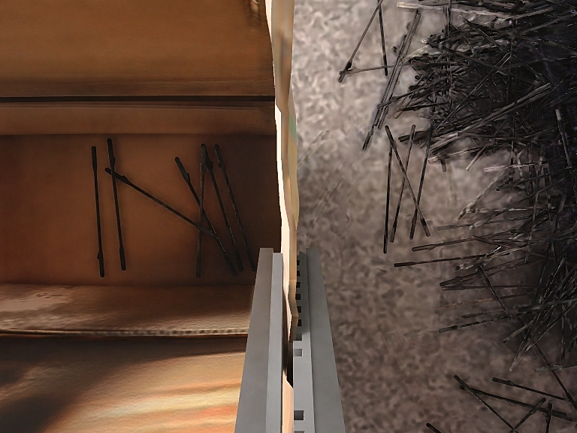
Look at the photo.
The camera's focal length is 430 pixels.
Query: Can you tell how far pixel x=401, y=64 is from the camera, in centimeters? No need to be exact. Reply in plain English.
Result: Pixel x=401, y=64 sits about 43 centimetres away.
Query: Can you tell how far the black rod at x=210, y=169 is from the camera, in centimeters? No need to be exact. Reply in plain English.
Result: The black rod at x=210, y=169 sits about 38 centimetres away.
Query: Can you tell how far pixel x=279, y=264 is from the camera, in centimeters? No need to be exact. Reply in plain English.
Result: Pixel x=279, y=264 sits about 12 centimetres away.
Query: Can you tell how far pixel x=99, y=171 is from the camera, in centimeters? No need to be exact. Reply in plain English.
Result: Pixel x=99, y=171 sits about 39 centimetres away.
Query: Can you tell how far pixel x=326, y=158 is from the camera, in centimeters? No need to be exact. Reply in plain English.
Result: Pixel x=326, y=158 sits about 43 centimetres away.
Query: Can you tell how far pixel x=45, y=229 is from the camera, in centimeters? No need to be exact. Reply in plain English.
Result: Pixel x=45, y=229 sits about 39 centimetres away.
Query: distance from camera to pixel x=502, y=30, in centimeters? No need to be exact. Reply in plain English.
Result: Roughly 41 centimetres.
